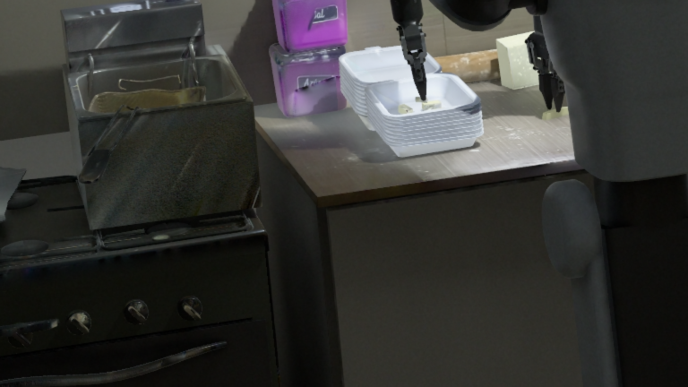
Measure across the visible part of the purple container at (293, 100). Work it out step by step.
Real size ≈ 9.2 cm
Opposite edges: (305, 62), (313, 114)
Size in the image = √((313 − 305)² + (114 − 62)²) = 53 px
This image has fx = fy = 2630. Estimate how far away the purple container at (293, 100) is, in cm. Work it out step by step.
Depth = focal length × real size / size in the image = 2630 × 9.2 / 53 = 456.5 cm
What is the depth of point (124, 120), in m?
4.003
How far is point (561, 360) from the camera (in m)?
4.177
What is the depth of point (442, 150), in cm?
418.8
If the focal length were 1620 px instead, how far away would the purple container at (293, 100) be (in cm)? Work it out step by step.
Depth = focal length × real size / size in the image = 1620 × 9.2 / 53 = 281.2 cm
